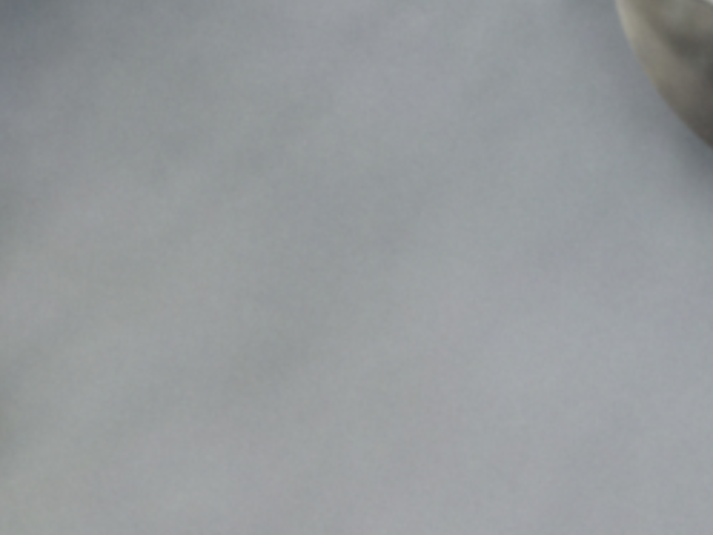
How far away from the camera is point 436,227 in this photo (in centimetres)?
28.5

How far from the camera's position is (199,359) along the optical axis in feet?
0.94

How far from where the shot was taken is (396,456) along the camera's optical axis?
0.27 m

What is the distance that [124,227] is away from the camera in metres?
0.30

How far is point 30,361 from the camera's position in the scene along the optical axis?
29.2 cm

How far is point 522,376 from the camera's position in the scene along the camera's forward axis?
0.27 m

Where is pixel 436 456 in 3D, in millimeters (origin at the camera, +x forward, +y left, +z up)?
(270, -10, -23)

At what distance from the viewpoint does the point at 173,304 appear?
0.952 ft

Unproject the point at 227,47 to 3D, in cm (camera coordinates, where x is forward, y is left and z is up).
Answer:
(30.8, 1.8, 3.1)

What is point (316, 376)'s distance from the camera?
28.0 centimetres

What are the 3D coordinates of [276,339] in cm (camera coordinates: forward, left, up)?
(28.4, 1.0, -0.9)

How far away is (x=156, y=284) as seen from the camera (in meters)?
0.29
